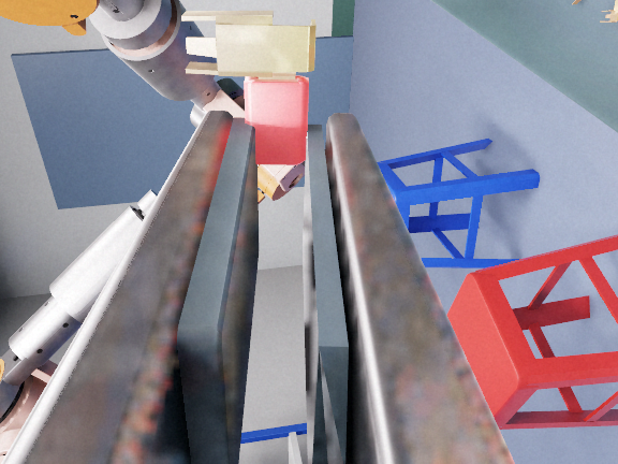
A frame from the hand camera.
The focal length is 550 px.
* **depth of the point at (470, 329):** 127.2 cm
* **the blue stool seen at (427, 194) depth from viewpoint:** 170.7 cm
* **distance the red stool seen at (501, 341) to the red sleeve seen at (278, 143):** 116.1 cm
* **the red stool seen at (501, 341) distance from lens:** 113.7 cm
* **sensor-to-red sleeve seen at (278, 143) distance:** 7.1 cm
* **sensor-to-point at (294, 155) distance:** 7.2 cm
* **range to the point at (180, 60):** 40.0 cm
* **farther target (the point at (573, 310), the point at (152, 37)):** The point at (573, 310)
